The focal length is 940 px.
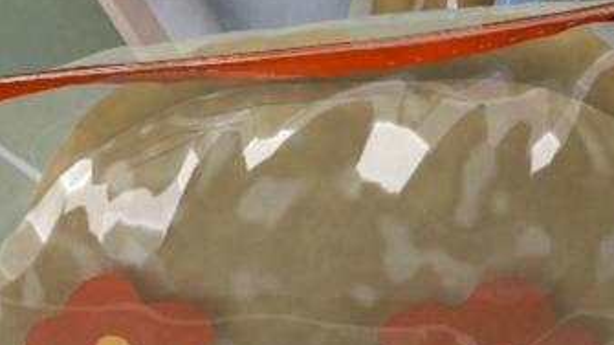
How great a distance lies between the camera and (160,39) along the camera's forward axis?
0.537ft

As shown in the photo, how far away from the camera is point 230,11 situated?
21.5 cm

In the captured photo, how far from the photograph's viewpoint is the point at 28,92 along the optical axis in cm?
7.4

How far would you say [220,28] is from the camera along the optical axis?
0.210 m

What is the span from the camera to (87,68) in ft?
0.245

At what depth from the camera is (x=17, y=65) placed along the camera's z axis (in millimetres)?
225

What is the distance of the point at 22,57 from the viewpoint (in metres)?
0.225

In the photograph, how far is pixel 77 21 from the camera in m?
0.222

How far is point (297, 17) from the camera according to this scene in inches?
8.44
